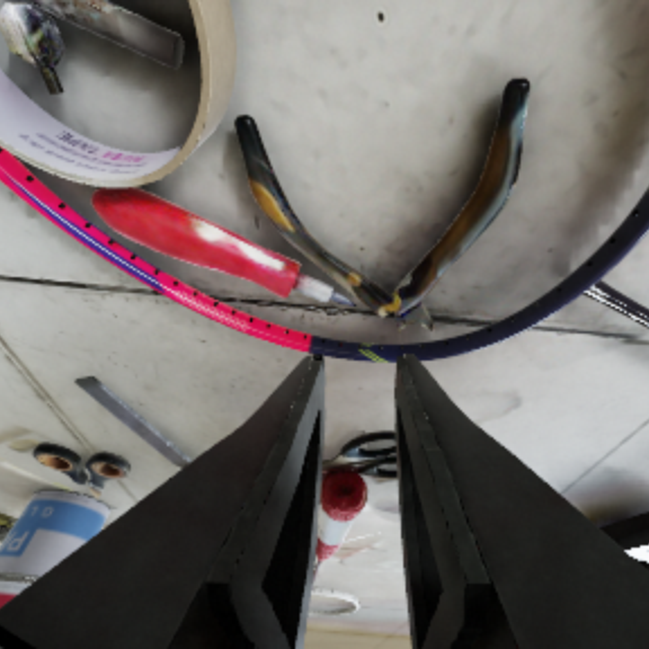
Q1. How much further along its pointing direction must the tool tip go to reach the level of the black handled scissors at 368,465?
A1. roughly 8.7 centimeters

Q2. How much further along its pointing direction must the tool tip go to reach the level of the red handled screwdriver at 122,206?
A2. roughly 5.5 centimeters

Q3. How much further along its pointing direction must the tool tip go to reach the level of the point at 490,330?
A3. roughly 6.4 centimeters

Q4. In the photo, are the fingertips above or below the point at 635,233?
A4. below

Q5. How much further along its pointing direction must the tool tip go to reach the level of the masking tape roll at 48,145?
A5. roughly 5.4 centimeters

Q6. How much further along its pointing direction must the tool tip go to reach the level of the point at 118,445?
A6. roughly 9.4 centimeters

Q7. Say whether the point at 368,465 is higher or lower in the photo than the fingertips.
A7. lower

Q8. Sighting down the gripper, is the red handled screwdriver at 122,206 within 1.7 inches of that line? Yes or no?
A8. no

